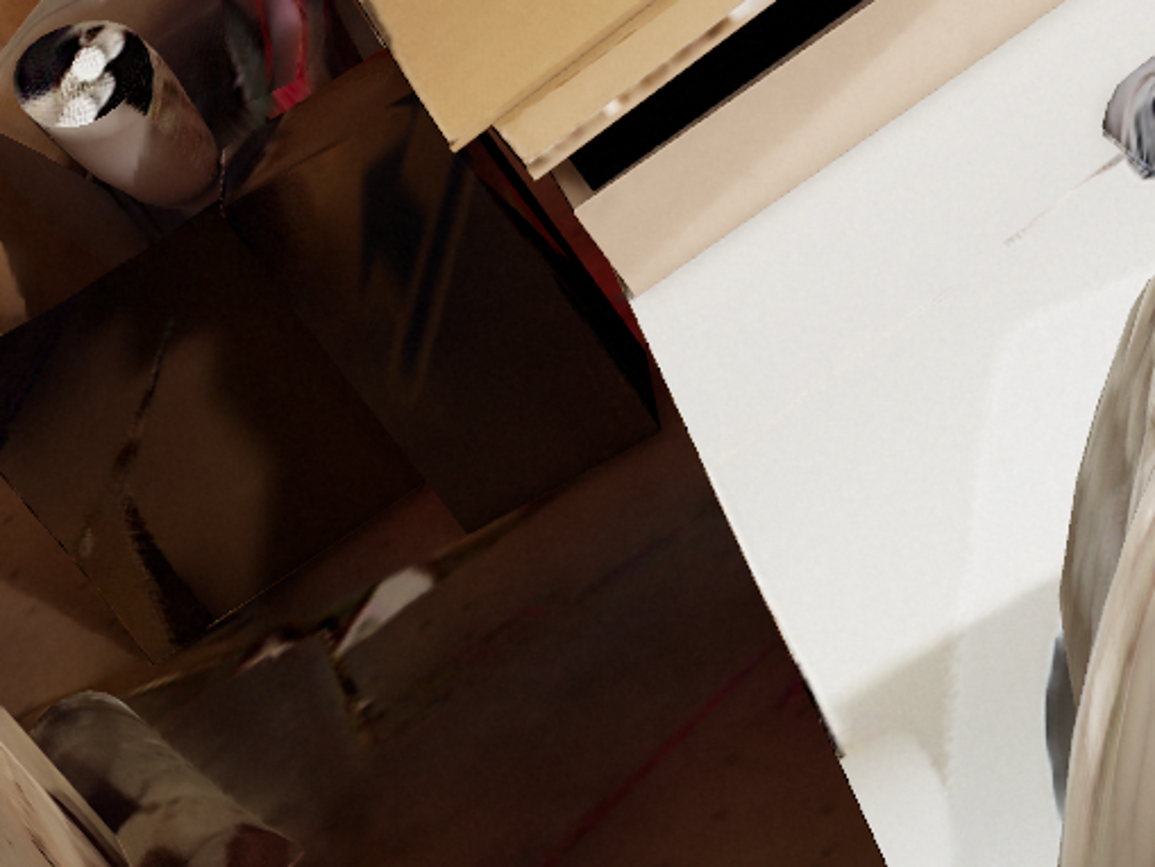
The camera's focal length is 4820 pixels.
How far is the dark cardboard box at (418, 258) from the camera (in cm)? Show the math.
Actual size ≈ 42.8 cm
Endpoints: (301, 102), (579, 473)
Apparent size = √((579 - 301)² + (473 - 102)²) = 464 px
Depth = focal length × actual size / apparent size = 4820 × 42.8 / 464 = 444.6 cm
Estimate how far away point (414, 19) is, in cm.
314.9
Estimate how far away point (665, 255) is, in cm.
308.3
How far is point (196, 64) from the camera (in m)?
4.318
